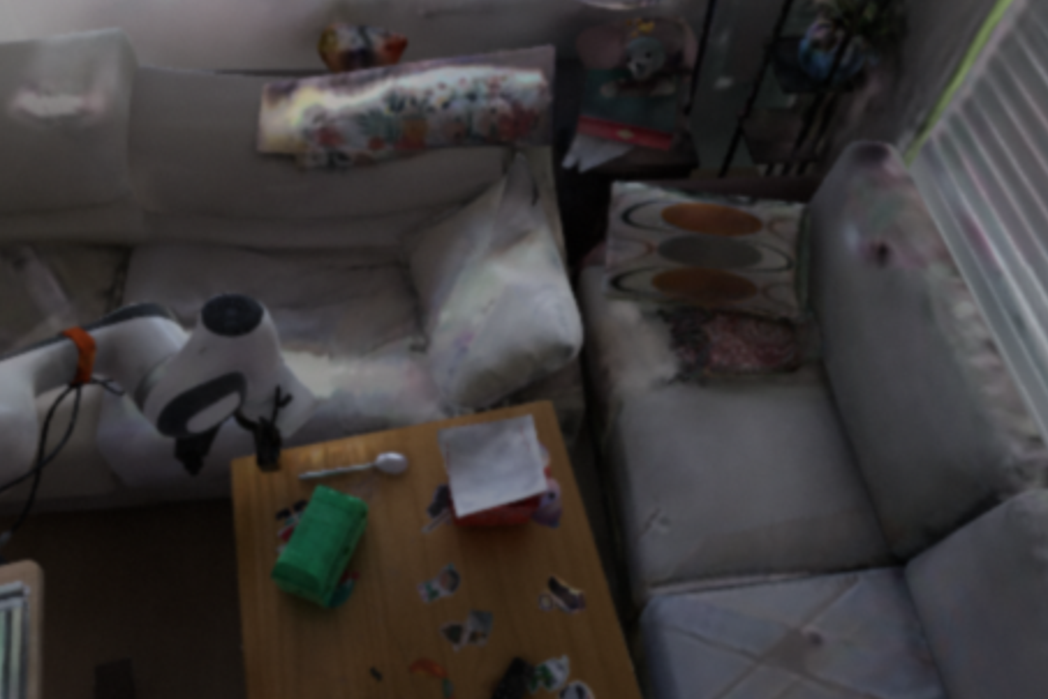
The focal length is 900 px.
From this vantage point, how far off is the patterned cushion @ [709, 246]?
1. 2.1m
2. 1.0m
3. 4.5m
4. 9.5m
1
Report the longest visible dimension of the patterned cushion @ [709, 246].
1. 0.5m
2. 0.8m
1
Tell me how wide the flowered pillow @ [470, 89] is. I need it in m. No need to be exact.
0.2m.
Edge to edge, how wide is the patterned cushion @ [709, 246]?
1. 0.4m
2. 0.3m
2
